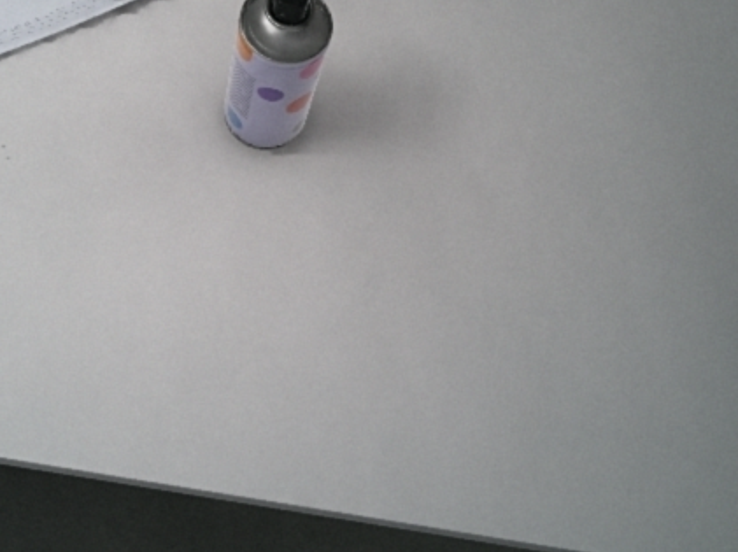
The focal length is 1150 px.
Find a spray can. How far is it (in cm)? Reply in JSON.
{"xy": [270, 76], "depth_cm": 72.3}
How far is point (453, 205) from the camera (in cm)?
82.4
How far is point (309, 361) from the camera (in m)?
0.76
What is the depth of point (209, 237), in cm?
79.0
